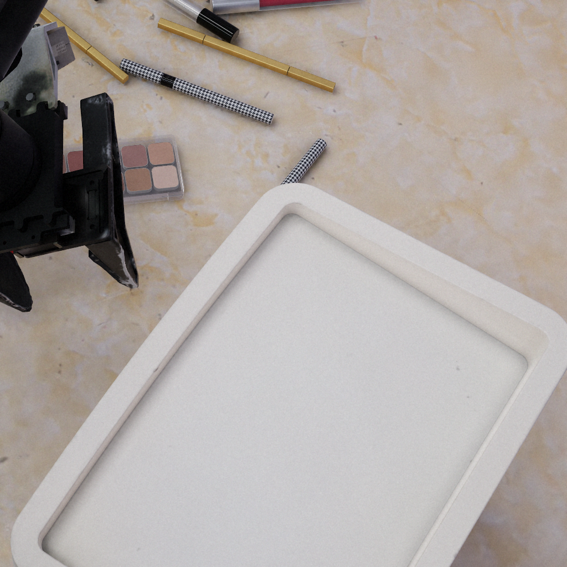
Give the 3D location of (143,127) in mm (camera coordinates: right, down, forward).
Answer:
(-111, -124, 1101)

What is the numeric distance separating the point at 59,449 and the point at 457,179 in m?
0.385

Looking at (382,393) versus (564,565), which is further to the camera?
(564,565)

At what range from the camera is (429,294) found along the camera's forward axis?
792 mm

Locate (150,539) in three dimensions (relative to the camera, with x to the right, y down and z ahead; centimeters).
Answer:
(-6.9, 13.2, 71.7)

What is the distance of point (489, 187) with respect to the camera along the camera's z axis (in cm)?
111.6

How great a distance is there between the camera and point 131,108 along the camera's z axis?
3.631 feet

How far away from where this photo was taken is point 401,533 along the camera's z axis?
0.734m

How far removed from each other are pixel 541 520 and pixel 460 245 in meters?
0.225

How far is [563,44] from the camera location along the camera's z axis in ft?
3.890

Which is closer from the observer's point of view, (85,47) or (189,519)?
(189,519)

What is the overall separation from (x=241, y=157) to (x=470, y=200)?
0.613 ft

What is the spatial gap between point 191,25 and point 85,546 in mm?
559

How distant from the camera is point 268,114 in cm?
110.9

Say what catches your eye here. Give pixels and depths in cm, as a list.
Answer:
- houndstooth pen (202,95): 111.0 cm

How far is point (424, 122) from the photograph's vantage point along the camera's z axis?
113.5 cm

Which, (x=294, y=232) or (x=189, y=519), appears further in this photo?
(x=294, y=232)

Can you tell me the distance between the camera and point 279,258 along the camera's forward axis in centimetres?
79.4
